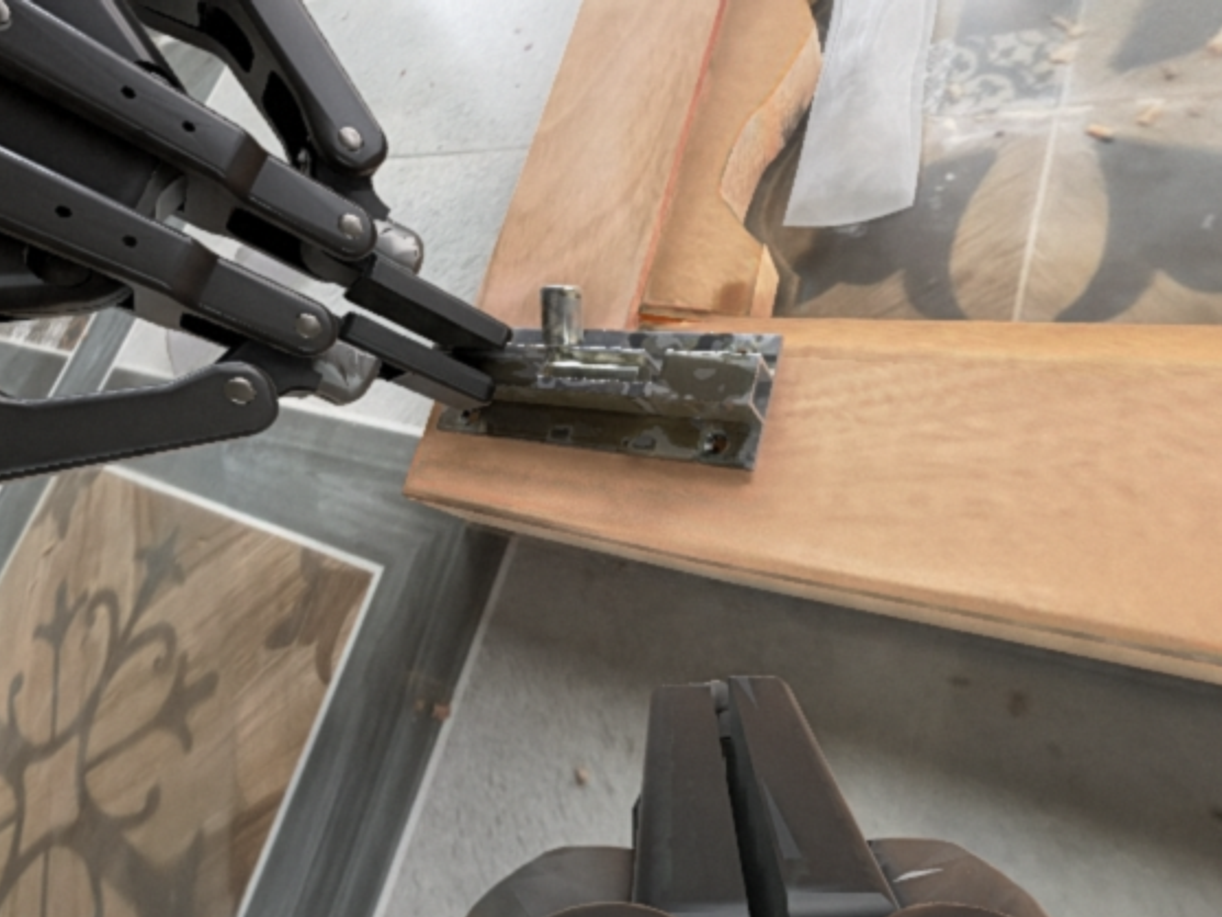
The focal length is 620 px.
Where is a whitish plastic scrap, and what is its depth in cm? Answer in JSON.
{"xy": [854, 176], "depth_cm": 17.9}
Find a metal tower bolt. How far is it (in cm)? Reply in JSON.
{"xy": [624, 376], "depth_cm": 14.7}
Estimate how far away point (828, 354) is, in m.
0.143
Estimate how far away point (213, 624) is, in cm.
24.1
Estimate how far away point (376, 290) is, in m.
0.148
